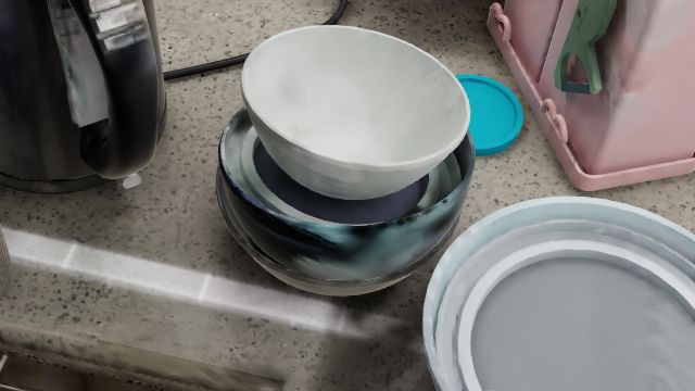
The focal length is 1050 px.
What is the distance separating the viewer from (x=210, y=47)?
837 mm

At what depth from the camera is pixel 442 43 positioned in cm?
86.0

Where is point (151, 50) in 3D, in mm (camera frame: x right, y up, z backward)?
(-109, 80, -584)

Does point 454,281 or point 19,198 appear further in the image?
point 19,198

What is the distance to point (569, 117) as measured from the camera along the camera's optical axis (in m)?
0.776

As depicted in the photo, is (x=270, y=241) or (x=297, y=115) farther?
(x=297, y=115)

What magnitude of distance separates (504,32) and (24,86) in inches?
14.43

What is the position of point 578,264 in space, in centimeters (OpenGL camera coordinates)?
(14.2, -4.3, -65.1)

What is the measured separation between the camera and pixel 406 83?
696 millimetres

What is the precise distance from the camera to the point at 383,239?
613 mm

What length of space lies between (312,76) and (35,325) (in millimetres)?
238

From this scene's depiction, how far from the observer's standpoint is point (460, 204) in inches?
25.46

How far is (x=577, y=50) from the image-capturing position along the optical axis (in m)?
0.726

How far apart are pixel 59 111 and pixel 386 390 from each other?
0.893ft

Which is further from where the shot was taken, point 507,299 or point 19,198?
point 19,198

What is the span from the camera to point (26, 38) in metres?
0.629

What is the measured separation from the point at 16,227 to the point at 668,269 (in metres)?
0.425

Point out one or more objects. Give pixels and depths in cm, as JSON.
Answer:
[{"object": "light blue bowl", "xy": [493, 228], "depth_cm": 64.2}, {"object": "white bowl", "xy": [349, 110], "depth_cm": 70.5}, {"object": "green peeler", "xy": [586, 14], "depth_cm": 70.4}]
